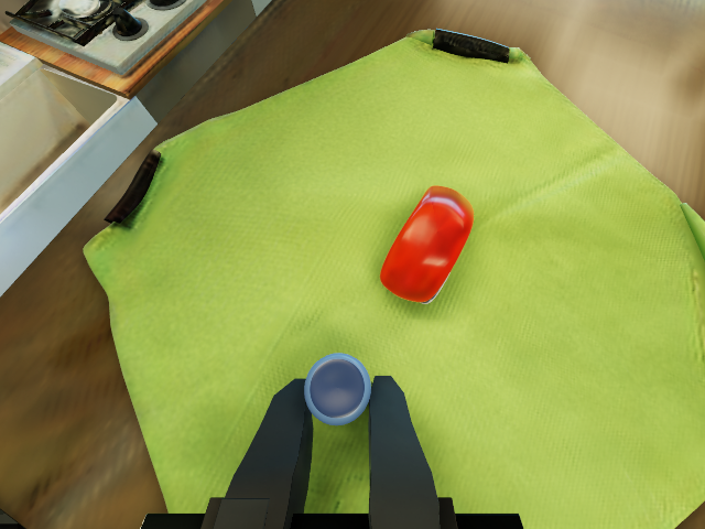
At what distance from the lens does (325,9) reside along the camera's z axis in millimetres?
237

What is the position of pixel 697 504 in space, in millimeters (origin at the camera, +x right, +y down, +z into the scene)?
(140, 97, 123)

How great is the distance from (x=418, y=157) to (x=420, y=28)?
116 mm

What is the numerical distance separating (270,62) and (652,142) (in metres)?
0.25

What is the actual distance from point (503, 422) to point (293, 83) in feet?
0.75

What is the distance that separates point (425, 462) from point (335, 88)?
0.21 meters

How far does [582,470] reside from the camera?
129 mm

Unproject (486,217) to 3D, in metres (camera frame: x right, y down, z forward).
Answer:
(0.073, -0.025, 0.169)

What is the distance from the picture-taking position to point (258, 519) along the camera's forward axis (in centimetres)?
7.6

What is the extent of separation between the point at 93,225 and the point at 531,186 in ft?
0.80

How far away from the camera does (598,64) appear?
212mm

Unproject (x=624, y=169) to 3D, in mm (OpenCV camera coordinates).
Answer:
(158, -55, 179)

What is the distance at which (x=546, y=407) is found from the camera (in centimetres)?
13.8

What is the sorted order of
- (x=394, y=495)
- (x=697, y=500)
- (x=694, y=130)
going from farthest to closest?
1. (x=694, y=130)
2. (x=697, y=500)
3. (x=394, y=495)

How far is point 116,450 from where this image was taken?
0.14 metres

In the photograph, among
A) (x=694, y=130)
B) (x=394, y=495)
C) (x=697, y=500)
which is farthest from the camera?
(x=694, y=130)

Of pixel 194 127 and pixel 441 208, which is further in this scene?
pixel 194 127

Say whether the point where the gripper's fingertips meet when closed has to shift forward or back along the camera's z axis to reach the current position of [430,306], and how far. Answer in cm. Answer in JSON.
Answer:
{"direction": "forward", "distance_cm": 3.9}

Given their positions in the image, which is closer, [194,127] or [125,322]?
[125,322]

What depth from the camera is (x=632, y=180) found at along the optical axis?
176 millimetres

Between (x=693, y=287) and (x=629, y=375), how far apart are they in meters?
0.06

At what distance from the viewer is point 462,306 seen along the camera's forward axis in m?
0.15

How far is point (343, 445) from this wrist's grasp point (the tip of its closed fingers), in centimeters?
3.7

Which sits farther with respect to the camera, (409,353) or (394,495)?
(409,353)

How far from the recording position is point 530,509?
125mm

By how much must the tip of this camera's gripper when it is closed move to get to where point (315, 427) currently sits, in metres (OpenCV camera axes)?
(-0.012, 0.025, 0.022)

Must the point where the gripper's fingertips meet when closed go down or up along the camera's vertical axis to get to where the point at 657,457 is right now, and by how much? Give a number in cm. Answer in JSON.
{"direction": "down", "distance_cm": 3.6}
